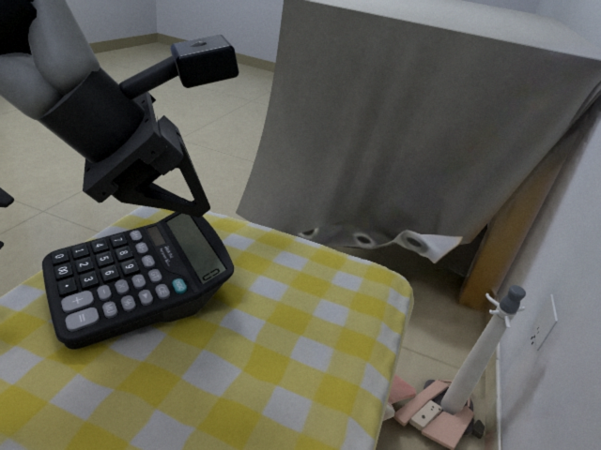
Depth of the wall socket at (551, 320) from the viewer?
864 millimeters
Depth of pixel (473, 100) from the viewer?
1085 millimeters
Depth of the black calculator at (173, 253) from the viewer?
407 millimeters
Depth of pixel (270, 136) from the viewer?
1312 millimeters
Depth of pixel (341, 127) from the viewer?
1252 millimeters
Depth of pixel (196, 235) from the viewer?
420 millimeters
Find the distance between pixel (560, 352) and the camera.
788 millimeters
How far back from the lens is pixel (488, 181)?
1146 millimeters
